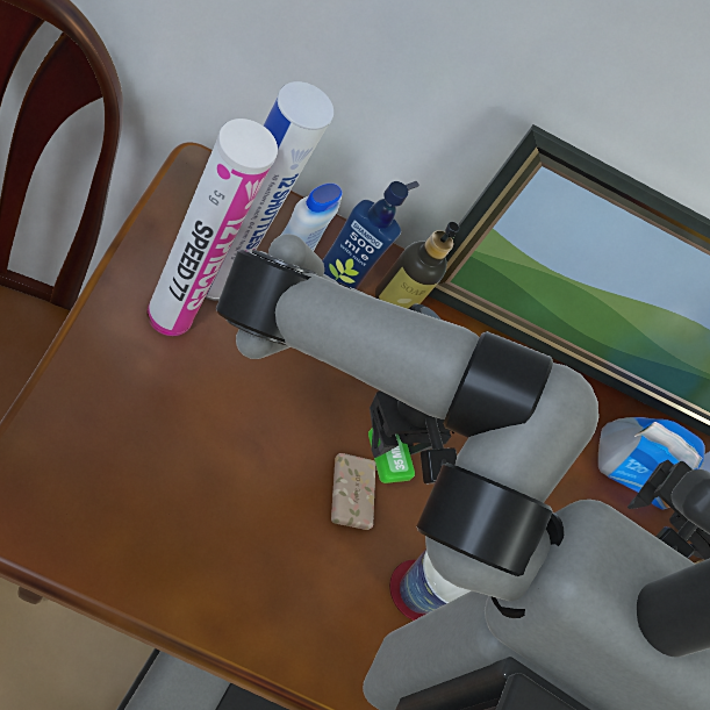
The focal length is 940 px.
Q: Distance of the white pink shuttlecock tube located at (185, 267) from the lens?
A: 118.8 centimeters
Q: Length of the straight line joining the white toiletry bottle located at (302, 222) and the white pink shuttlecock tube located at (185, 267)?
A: 19.6 centimeters
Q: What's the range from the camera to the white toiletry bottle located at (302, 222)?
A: 130.1 centimeters
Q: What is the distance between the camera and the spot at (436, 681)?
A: 90.8 centimeters
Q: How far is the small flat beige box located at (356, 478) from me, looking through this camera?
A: 131.3 centimeters
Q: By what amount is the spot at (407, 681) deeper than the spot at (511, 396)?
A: 20.0 centimeters
